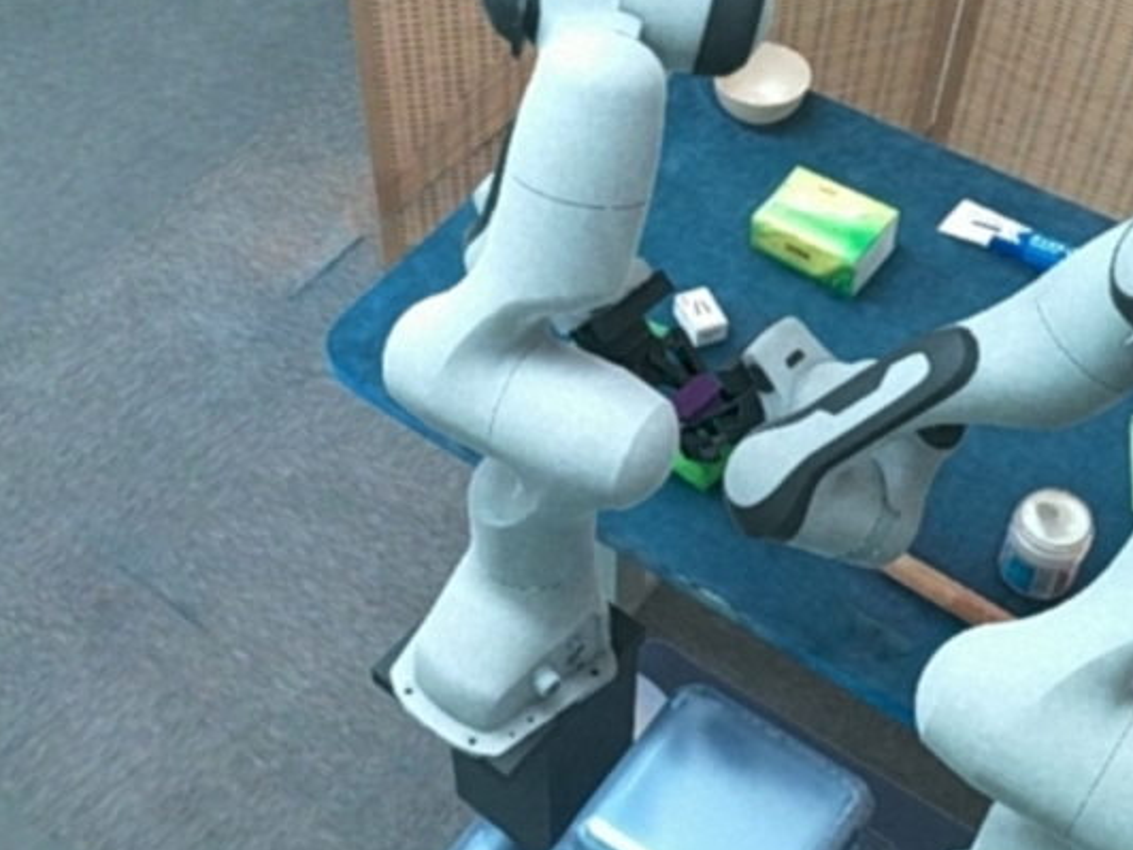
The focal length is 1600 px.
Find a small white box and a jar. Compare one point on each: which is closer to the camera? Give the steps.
Small white box: at (703, 312), depth ≈ 176.4 cm
Jar: at (1036, 582), depth ≈ 151.7 cm
Compare the depths: 151.7 < 176.4
Closer: jar
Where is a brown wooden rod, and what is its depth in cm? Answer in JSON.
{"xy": [927, 578], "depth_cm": 153.2}
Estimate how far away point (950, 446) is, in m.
1.334
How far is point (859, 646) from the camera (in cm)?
151.8
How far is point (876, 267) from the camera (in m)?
1.800
